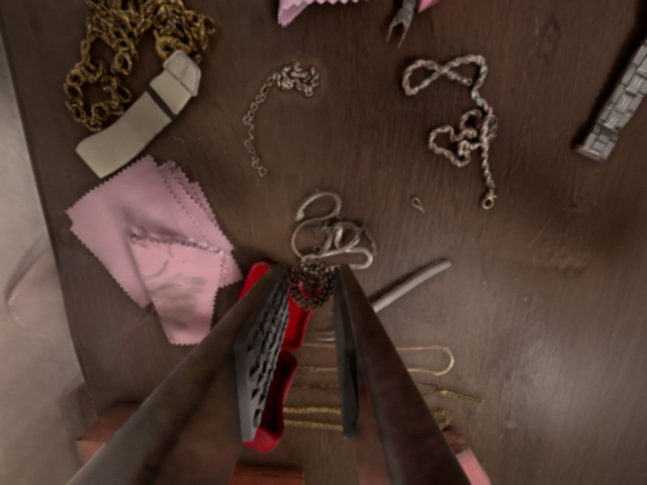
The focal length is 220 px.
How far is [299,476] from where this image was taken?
19.4 cm

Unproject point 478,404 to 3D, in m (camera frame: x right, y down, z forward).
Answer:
(0.134, 0.140, 0.186)

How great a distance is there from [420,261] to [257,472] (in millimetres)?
236

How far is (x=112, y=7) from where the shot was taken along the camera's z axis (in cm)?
12.1

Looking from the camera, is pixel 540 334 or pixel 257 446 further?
pixel 540 334

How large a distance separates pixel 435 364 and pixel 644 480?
248 mm

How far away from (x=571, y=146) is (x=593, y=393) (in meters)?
0.21

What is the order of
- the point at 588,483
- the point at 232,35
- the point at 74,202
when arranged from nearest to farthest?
the point at 232,35 < the point at 74,202 < the point at 588,483

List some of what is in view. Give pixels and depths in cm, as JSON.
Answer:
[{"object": "silver rope chain", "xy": [485, 140], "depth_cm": 13.7}, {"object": "short white band", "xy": [185, 78], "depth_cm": 12.7}, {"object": "round filigree pendant", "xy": [309, 283], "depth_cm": 8.9}, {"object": "folded pink cloth", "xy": [160, 264], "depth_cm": 14.7}, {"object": "pink cloths", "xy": [107, 208], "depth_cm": 14.9}, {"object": "curved silver tweezers", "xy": [444, 263], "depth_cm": 15.7}]

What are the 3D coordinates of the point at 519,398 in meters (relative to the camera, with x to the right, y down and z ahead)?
(0.168, 0.134, 0.185)

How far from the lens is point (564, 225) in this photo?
0.15 m

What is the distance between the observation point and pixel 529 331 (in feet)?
0.56

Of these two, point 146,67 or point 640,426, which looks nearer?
point 146,67

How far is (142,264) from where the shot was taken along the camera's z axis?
0.15 meters

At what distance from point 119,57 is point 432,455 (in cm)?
21.1

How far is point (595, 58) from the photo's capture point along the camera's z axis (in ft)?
0.44

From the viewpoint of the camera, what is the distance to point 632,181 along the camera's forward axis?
148 mm

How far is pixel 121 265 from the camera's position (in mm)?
157
